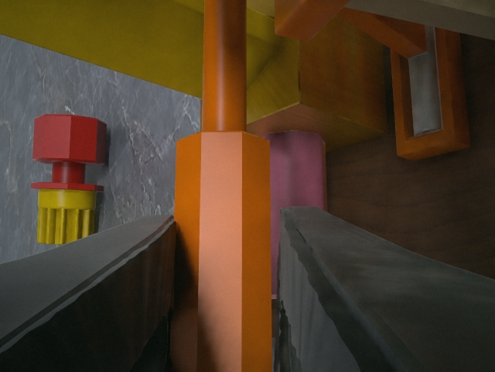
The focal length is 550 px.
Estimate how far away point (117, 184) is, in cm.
27.1
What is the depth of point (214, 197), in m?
0.07
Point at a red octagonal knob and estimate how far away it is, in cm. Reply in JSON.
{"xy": [53, 135], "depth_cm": 26.1}
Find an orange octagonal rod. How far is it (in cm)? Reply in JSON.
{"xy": [217, 289], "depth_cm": 6.3}
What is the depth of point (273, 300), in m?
0.15
